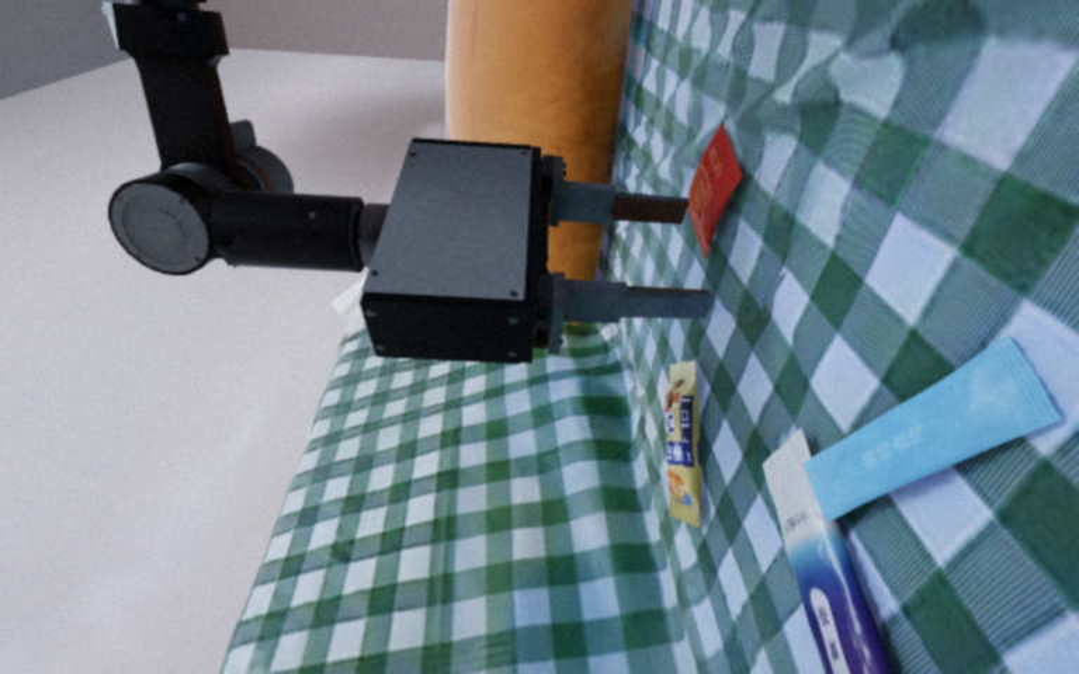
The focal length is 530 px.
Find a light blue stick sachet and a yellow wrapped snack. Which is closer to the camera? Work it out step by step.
Light blue stick sachet: at (944, 433), depth ≈ 16.1 cm
Yellow wrapped snack: at (683, 486), depth ≈ 36.4 cm
Compare the depths: 16.1 < 36.4
Closer to the camera: light blue stick sachet
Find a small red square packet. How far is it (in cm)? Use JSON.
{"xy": [715, 173], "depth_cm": 33.3}
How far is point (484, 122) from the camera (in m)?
0.680
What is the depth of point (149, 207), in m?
0.288
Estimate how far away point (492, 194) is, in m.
0.301
